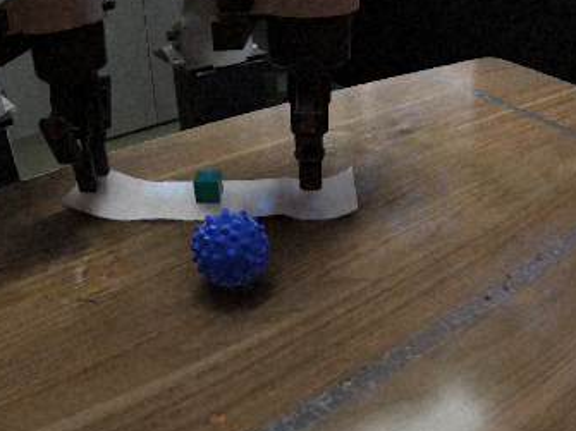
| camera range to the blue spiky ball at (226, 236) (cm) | 40 |
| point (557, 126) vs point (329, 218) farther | point (557, 126) |
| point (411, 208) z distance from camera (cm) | 52 |
